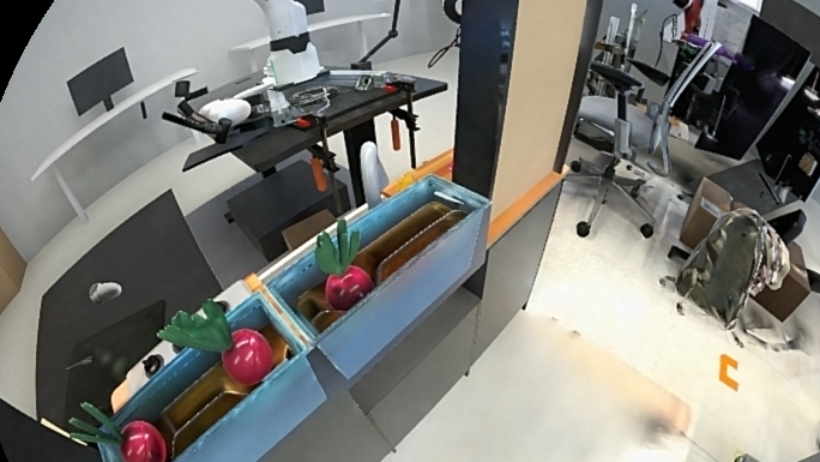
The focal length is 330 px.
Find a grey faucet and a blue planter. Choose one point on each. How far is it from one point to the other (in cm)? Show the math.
Grey faucet: pixel (375, 171), depth ≈ 38.5 cm
Blue planter: pixel (407, 226), depth ≈ 40.1 cm
Gap in the image plane ≈ 7.8 cm
Depth gap = 40.1 - 38.5 = 1.6 cm
Total distance = sqrt(gap in the image plane^2 + depth gap^2) = sqrt(7.8^2 + 1.6^2) = 8.0 cm
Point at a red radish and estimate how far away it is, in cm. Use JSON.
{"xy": [140, 441], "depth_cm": 18.0}
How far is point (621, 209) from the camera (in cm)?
163.2
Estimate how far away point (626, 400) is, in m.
0.927
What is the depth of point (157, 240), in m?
1.427
